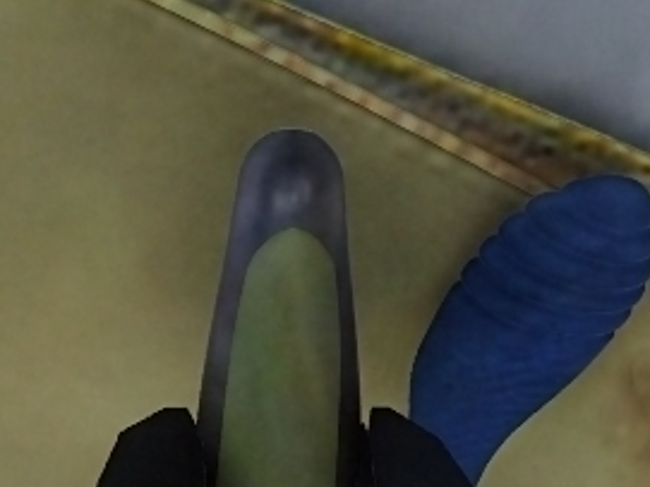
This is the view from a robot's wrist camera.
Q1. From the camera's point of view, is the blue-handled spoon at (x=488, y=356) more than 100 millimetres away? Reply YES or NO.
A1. YES

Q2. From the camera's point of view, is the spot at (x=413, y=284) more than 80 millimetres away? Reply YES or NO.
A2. YES

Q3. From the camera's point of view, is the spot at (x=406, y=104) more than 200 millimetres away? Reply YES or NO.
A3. NO

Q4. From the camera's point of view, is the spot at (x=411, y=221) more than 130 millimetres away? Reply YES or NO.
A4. YES

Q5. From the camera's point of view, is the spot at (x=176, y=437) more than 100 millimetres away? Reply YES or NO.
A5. YES

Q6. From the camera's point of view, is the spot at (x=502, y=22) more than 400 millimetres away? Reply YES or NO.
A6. NO

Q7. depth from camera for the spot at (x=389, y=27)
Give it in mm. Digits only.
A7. 172

